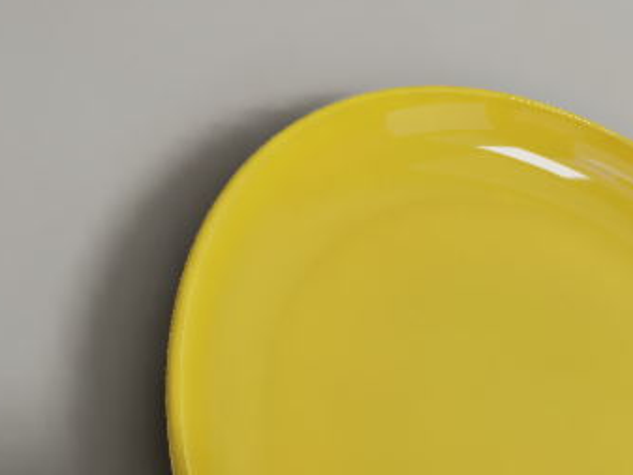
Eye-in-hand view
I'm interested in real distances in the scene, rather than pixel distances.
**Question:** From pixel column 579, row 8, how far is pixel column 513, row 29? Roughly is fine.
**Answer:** 4 centimeters

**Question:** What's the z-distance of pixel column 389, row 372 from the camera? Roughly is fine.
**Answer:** 21 centimeters

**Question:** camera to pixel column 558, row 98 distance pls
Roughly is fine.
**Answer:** 31 centimeters

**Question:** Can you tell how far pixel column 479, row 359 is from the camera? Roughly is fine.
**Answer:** 22 centimeters

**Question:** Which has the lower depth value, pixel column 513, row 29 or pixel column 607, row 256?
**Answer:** pixel column 607, row 256

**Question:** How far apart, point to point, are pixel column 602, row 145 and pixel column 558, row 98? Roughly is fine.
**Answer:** 5 centimeters

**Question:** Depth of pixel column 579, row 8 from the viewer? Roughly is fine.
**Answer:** 35 centimeters

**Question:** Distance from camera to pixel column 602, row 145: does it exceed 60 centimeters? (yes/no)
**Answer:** no

